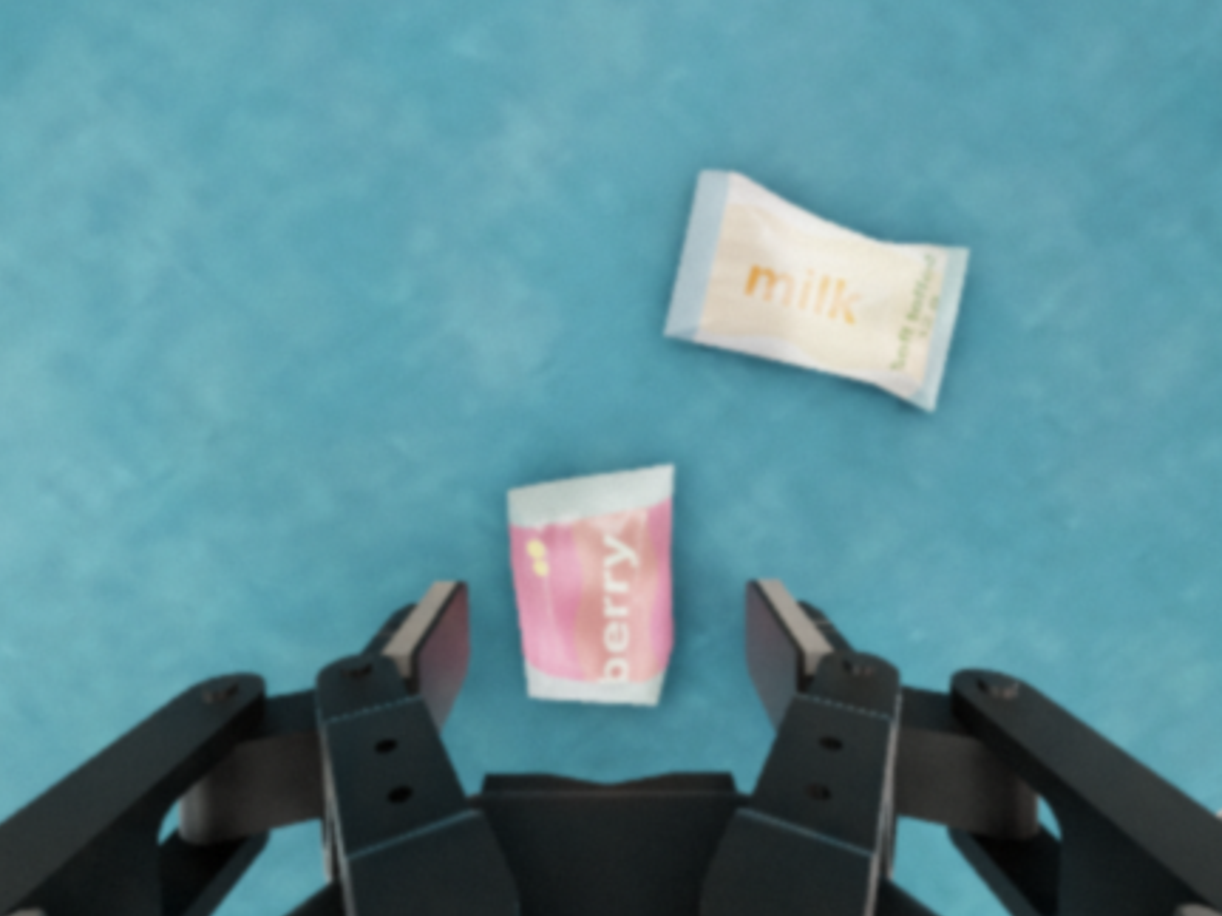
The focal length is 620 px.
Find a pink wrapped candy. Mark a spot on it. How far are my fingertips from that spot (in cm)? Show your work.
Where the fingertips would meet: at (607, 624), depth ≈ 14.4 cm
Pink wrapped candy: at (588, 596), depth ≈ 15.4 cm
Forward = object depth − fingertip depth = 15.4 − 14.4 = 1.0 cm
Right of the fingertips ≈ -0.5 cm
Down from the fingertips ≈ -0.2 cm
Total distance = √(forward² + right² + down²) = √(1.0² + (-0.5)² + (-0.2)²) = 1.1 cm
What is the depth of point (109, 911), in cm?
6.8
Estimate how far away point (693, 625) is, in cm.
16.9
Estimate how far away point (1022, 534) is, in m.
0.17
